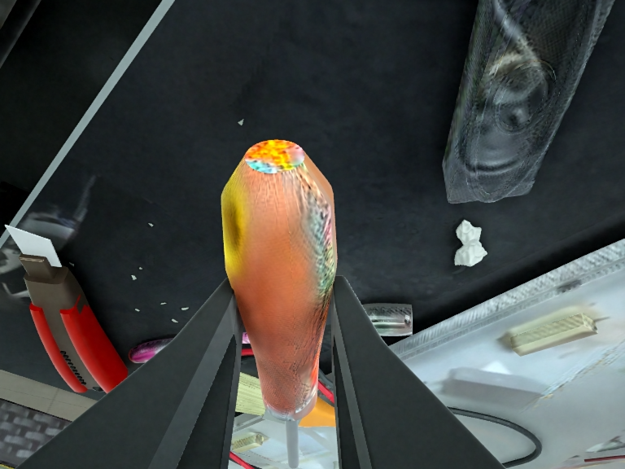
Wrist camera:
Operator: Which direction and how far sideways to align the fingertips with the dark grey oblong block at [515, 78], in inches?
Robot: right: 2.4 in
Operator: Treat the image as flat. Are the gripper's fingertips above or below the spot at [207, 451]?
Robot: above
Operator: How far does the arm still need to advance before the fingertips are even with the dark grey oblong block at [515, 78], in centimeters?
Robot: 4.0 cm
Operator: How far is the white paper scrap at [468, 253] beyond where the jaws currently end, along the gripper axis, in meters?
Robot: 0.080 m
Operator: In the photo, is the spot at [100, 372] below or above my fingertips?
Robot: below
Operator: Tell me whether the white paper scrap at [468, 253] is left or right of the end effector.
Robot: right
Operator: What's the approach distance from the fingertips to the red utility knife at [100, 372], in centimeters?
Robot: 10.1 cm
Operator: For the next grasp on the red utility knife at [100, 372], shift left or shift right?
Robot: left
